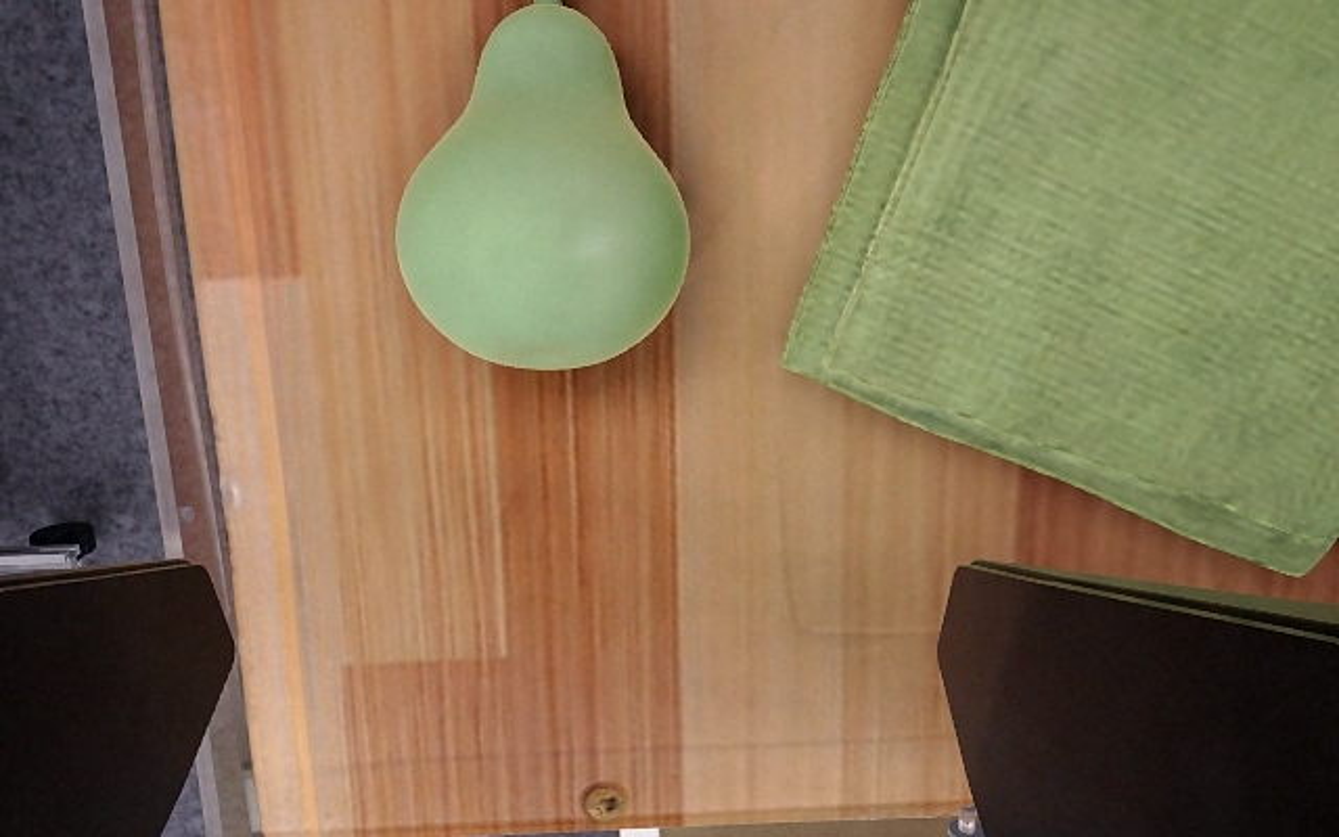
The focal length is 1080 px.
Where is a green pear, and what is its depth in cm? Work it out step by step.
Position in the image: (591, 237)
Edge pixels: (472, 91), (601, 361)
Span in the image = sqrt((601 - 472)^2 + (361 - 91)^2) = 299 px
Real span ≈ 4.2 cm
Depth = focal length * real span / span in the image = 1080 * 4.2 / 299 = 15.2 cm
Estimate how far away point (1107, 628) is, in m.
0.06
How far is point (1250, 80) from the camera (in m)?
0.17
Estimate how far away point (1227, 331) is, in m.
0.18
